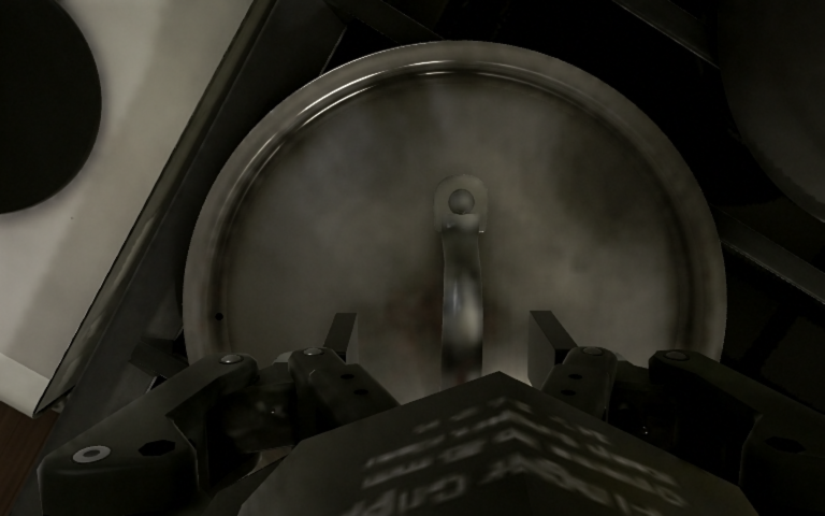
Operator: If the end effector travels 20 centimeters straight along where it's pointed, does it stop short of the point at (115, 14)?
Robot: no
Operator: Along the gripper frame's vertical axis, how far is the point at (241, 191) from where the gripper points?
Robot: The up/down offset of the point at (241, 191) from the tool axis, in the gripper's frame, is 4.5 centimeters up.
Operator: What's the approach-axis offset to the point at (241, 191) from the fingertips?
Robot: The fingertips would come level with the point at (241, 191) after a forward move of 3.5 centimeters.
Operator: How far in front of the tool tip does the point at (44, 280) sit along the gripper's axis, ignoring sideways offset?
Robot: In the gripper's forward direction, the gap from the tips to the point at (44, 280) measures 7.4 centimeters.
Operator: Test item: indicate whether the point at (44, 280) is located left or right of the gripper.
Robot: To center on the point at (44, 280), the arm must translate left.
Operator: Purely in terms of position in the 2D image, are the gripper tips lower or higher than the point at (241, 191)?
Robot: The gripper tips are lower in the 2D image.
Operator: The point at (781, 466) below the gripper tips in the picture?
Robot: Yes.
